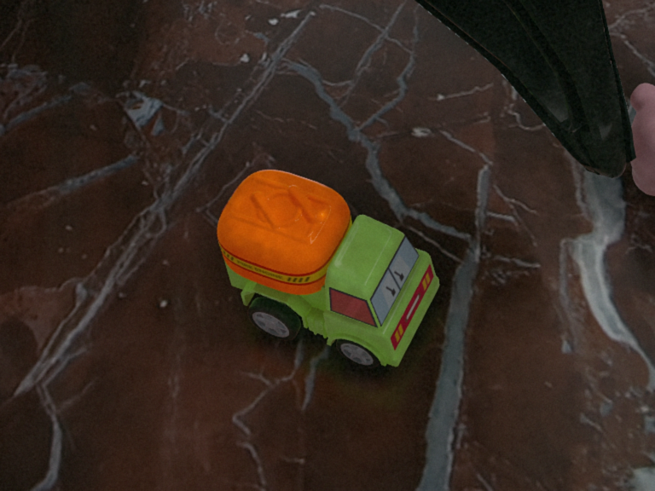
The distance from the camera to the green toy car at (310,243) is 13.2 inches.
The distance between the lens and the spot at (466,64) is 16.0 inches.
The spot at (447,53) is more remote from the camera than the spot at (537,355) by 2.2 inches.
